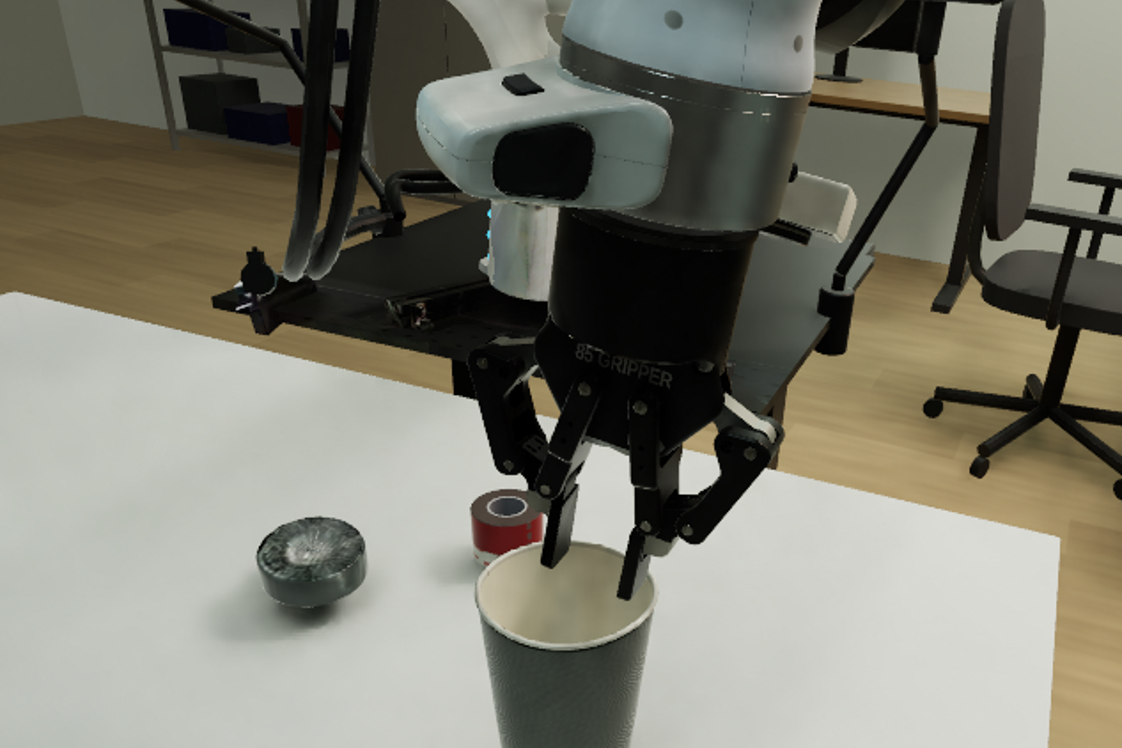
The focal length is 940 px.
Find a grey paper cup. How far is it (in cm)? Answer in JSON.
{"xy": [541, 667], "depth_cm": 42.8}
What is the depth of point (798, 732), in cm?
57.4
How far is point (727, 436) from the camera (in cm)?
37.5
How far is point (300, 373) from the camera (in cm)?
98.2
